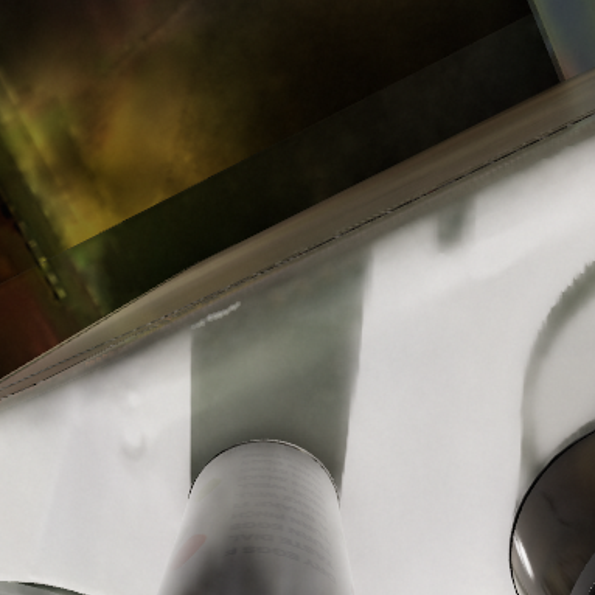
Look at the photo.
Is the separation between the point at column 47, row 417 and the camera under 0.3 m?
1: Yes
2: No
1: Yes
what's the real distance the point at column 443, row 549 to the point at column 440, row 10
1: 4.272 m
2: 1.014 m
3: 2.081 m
2: 1.014 m
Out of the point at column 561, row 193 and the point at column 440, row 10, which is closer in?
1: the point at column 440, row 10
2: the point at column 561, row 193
2: the point at column 561, row 193
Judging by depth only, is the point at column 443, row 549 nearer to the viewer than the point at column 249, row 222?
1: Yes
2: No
1: Yes
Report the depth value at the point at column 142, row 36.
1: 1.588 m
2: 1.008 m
2: 1.008 m
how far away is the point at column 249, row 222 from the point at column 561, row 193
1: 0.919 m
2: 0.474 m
1: 0.919 m
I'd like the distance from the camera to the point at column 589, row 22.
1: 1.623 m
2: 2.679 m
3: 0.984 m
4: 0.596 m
3: 0.984 m
